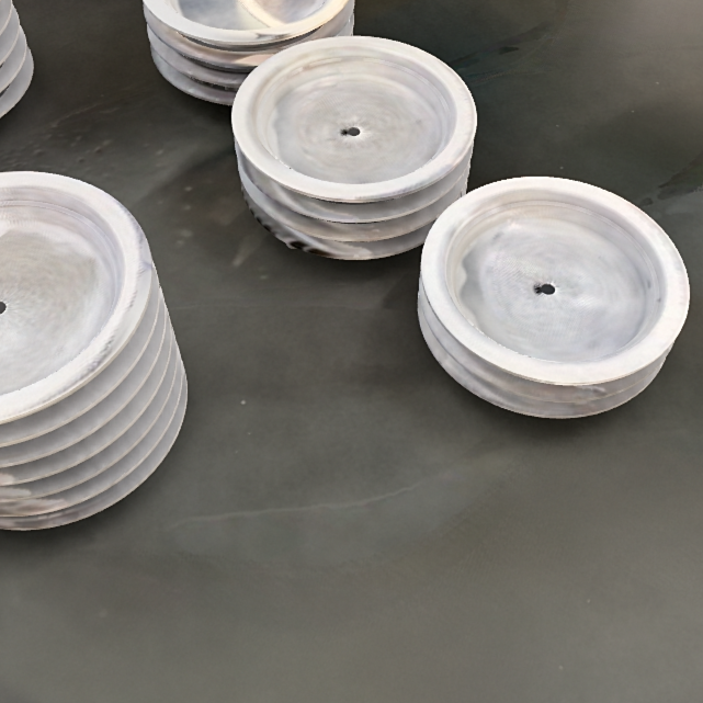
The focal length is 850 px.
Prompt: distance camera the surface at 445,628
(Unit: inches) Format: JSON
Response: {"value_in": 19.8}

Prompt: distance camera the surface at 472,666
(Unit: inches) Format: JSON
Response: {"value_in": 19.3}

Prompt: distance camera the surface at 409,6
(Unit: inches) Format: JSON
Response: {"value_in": 34.0}

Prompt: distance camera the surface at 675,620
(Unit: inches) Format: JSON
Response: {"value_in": 19.9}

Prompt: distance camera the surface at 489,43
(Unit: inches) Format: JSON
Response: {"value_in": 32.6}

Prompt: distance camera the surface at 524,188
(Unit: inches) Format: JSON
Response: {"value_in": 24.1}

